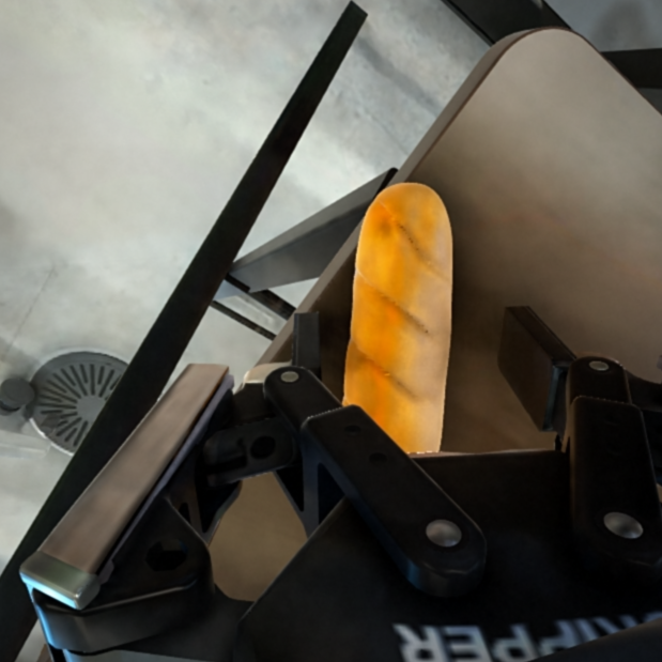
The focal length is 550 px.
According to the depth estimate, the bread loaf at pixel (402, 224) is 13.7 cm from the camera.
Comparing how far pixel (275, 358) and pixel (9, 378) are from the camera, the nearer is pixel (275, 358).
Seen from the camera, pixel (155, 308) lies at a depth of 91.7 cm.
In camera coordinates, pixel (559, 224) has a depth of 16.4 cm.
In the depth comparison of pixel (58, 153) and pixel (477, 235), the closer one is pixel (477, 235).
